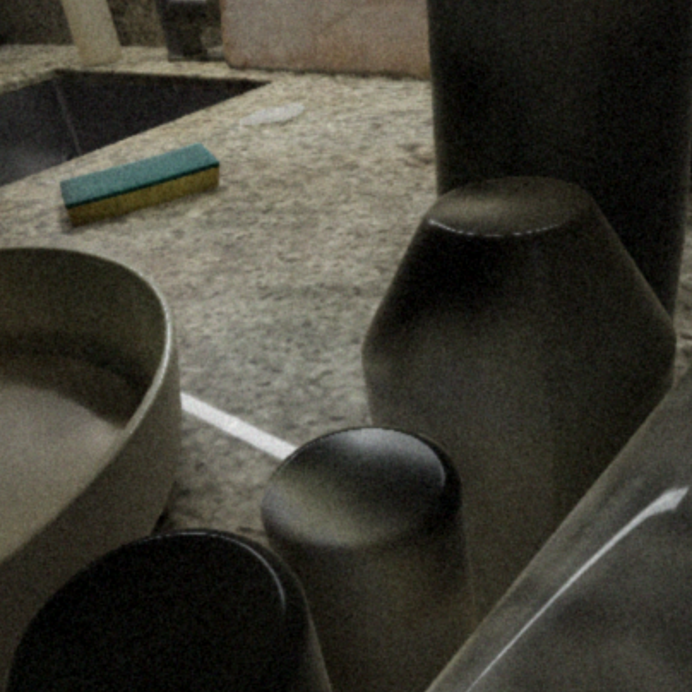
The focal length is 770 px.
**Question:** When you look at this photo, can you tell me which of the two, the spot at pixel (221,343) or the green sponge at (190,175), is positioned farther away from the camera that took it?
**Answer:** green sponge at (190,175)

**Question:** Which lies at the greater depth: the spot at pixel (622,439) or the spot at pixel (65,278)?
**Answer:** spot at pixel (65,278)

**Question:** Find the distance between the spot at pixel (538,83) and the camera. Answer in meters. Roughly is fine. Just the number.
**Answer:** 0.18

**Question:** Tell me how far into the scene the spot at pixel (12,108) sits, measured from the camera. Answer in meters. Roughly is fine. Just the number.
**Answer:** 1.19

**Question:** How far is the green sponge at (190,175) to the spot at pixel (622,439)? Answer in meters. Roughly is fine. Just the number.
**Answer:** 0.49

